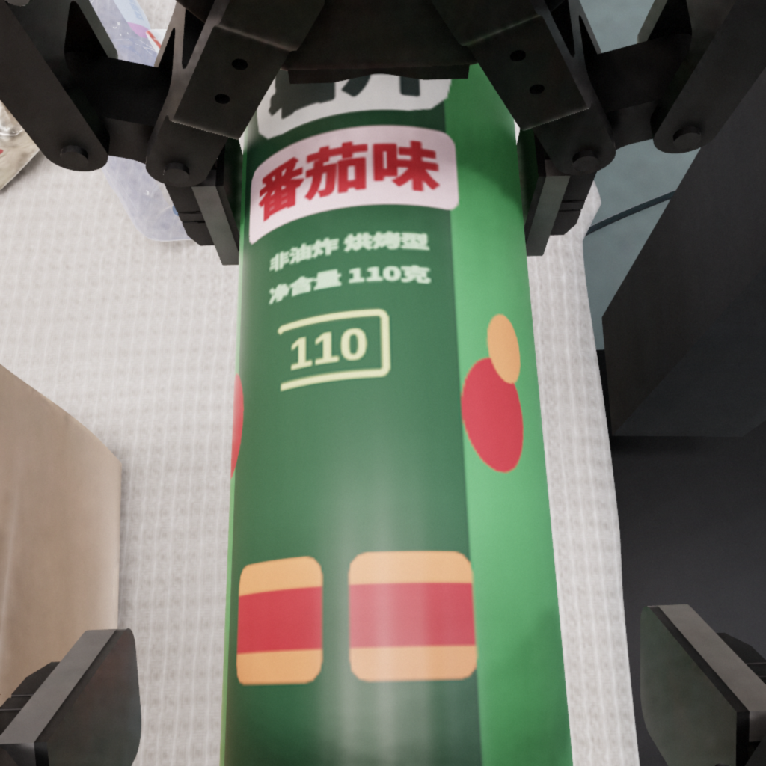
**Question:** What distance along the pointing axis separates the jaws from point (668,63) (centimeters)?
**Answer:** 2.4cm

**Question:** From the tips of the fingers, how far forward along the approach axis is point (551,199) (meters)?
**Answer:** 0.044m

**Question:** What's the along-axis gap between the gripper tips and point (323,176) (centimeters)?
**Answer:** 3.1cm

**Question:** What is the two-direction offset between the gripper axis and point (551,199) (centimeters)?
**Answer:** right by 3.6cm, up by 8.3cm

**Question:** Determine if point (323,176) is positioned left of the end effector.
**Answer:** yes

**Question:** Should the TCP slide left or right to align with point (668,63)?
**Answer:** right

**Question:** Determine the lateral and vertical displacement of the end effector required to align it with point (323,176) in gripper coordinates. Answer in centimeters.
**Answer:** left by 1.3cm, up by 8.6cm

